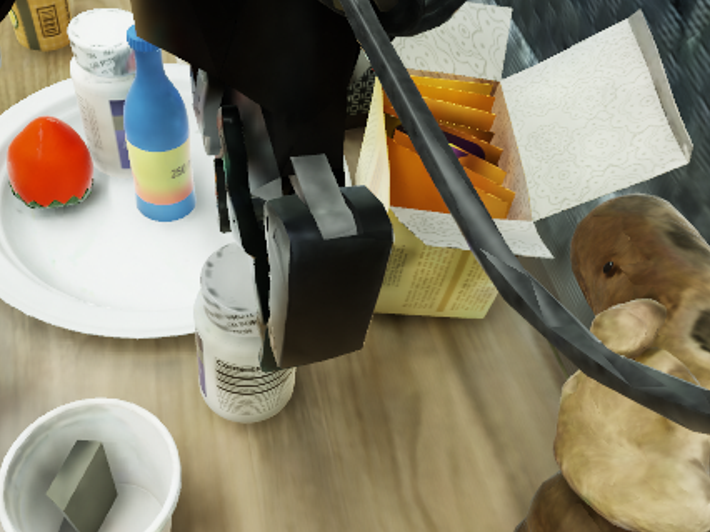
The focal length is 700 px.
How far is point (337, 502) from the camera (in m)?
0.314
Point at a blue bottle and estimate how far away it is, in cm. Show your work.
Location: (165, 147)
Edges: (123, 126), (187, 120)
Apparent size = √((187 − 123)² + (126 − 120)²) = 64 px
Actual size ≈ 3.2 cm
Distance = focal length × actual size / apparent size = 700 × 3.2 / 64 = 35.0 cm
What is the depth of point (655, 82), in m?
0.323
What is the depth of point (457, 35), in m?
0.378
